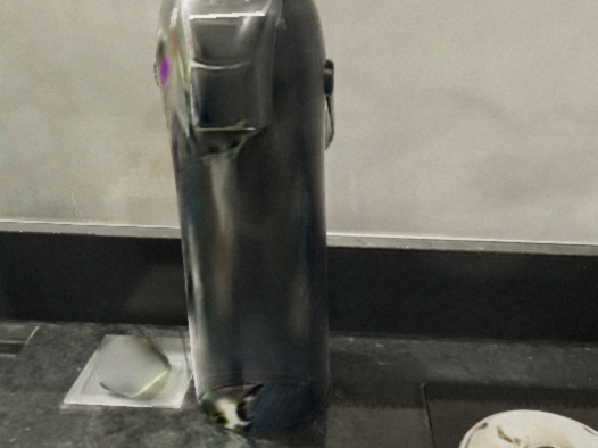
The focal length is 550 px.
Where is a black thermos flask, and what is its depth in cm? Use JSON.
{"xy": [244, 314], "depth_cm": 37.5}
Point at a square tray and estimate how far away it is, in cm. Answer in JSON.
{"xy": [156, 381], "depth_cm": 47.2}
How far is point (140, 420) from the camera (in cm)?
43.8
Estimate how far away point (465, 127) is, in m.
0.45
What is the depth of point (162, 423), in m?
0.43
